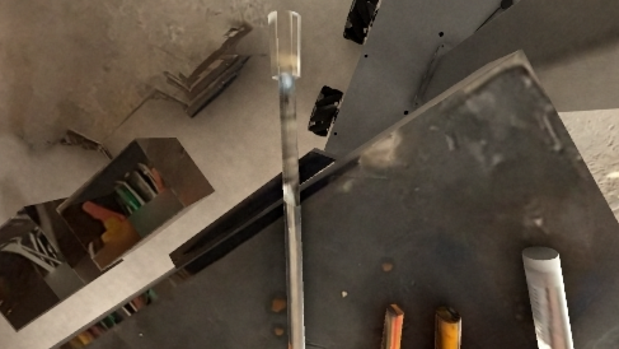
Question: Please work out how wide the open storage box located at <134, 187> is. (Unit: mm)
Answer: ~140 mm

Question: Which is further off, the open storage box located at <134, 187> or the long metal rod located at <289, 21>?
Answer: the open storage box

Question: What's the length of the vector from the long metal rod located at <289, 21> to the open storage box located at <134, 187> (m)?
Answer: ~0.496 m

